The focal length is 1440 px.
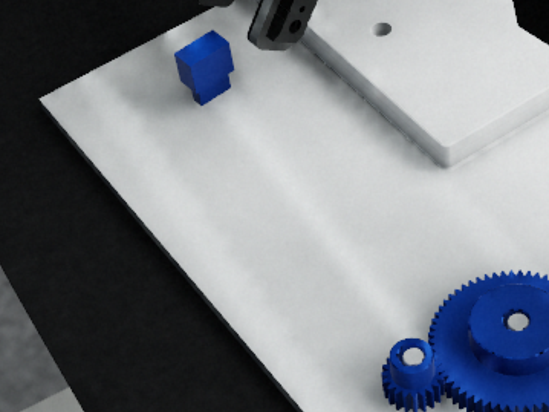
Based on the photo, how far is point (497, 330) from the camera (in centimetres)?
50.5

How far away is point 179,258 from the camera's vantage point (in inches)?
22.56

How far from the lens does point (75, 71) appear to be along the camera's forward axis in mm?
666

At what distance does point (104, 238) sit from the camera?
59.4cm

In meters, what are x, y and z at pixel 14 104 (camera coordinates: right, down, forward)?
(-0.118, -0.046, 0.656)

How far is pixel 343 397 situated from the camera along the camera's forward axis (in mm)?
518

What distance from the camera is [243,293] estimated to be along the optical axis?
1.827 ft

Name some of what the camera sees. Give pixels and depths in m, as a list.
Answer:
- small blue block (201, 63): 0.612 m
- small blue gear (412, 391): 0.504 m
- large blue gear (500, 374): 0.505 m

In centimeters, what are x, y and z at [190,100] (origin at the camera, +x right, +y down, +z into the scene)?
(-3.7, -4.6, 63.4)

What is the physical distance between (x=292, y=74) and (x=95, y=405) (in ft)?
0.598

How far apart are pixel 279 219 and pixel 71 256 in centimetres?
8.7

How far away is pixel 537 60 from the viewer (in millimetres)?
604

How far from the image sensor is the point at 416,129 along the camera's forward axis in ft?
1.938
